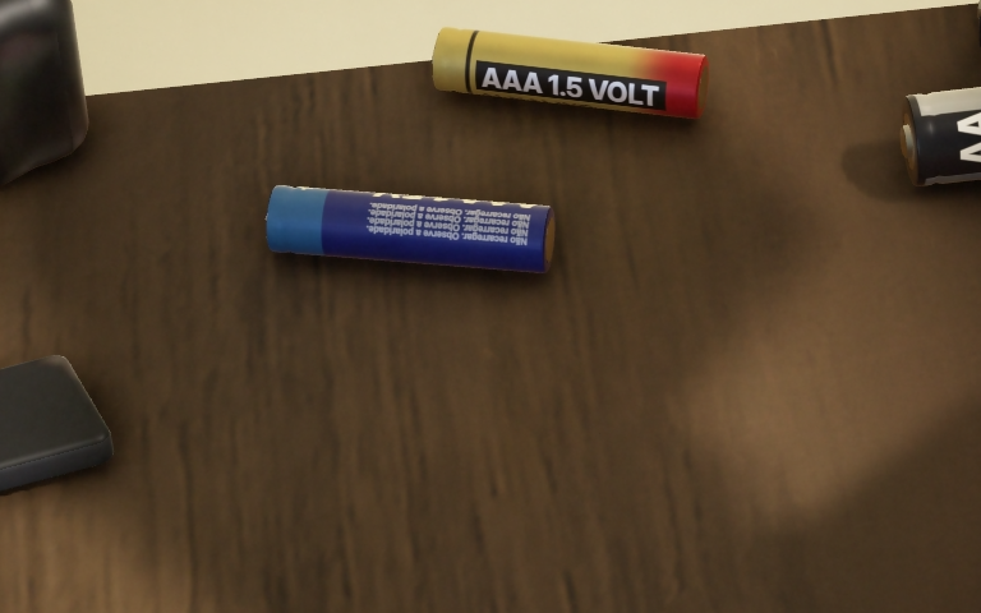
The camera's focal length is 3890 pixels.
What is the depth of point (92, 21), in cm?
130.7
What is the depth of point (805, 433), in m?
0.567
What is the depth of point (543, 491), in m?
0.561
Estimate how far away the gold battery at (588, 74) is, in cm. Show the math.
Actual size ~ 4.5 cm
Edge pixels: (432, 57), (707, 87)
Size in pixels = sqrt((707 - 432)**2 + (87 - 57)**2) = 277 px
Distance = focal length * actual size / size in pixels = 3890 * 4.5 / 277 = 63.2 cm
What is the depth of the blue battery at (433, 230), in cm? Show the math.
Actual size ~ 4.5 cm
Edge pixels: (265, 217), (554, 240)
Size in pixels = sqrt((554 - 265)**2 + (240 - 217)**2) = 290 px
Distance = focal length * actual size / size in pixels = 3890 * 4.5 / 290 = 60.4 cm
